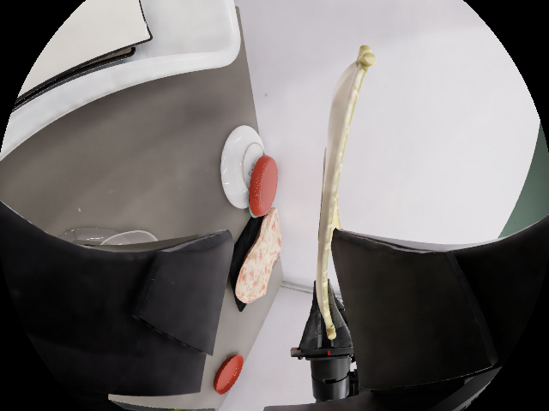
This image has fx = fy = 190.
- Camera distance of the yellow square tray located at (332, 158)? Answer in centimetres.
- The camera is separated from the yellow square tray located at (332, 158) by 9.9 centimeters.
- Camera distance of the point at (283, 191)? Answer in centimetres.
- The camera is separated from the point at (283, 191) by 62.6 centimeters.
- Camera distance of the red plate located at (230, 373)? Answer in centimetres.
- The camera is separated from the red plate located at (230, 373) by 48.4 centimeters.
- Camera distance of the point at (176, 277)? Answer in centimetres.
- The camera is separated from the point at (176, 277) by 4.0 centimeters.
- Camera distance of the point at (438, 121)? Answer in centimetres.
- The camera is separated from the point at (438, 121) by 31.8 centimeters.
